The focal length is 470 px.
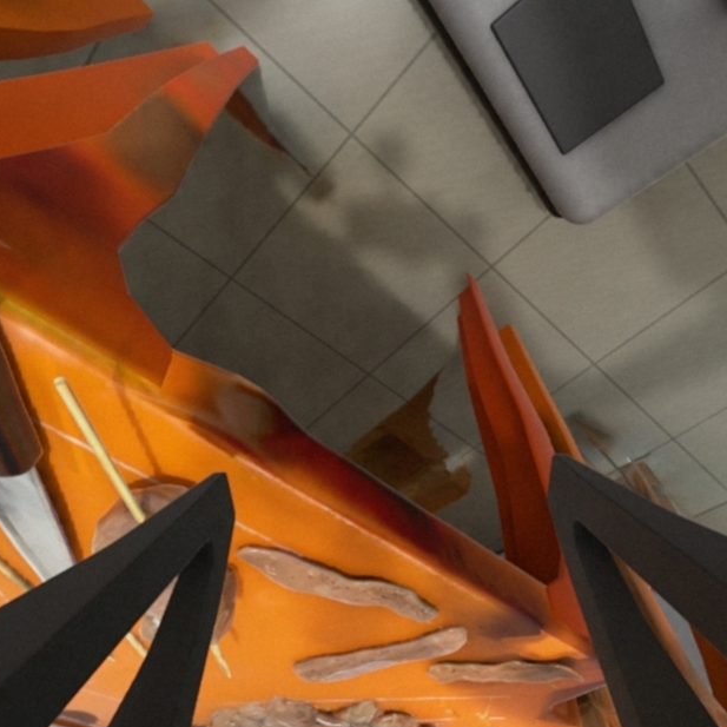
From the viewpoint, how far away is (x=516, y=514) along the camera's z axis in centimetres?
56.6

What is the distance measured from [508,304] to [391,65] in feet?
1.716

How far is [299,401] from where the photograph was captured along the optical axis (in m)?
1.185

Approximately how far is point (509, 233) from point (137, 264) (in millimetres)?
748

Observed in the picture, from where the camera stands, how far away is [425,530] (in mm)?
297

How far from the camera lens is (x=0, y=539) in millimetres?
274

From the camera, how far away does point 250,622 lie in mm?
330

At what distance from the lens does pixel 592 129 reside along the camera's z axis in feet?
2.004

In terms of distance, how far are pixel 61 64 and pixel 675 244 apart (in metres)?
1.154

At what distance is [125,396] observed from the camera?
0.210m

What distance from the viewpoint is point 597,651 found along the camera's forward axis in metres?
0.094

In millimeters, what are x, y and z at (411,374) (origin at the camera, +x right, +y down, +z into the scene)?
(117, 22, 1129)

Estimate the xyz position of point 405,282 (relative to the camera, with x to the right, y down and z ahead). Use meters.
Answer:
(0.090, -0.173, 0.979)

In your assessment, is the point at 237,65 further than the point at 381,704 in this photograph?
Yes

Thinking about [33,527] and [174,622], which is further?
[33,527]

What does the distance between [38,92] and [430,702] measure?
584mm

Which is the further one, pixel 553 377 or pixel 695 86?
pixel 553 377
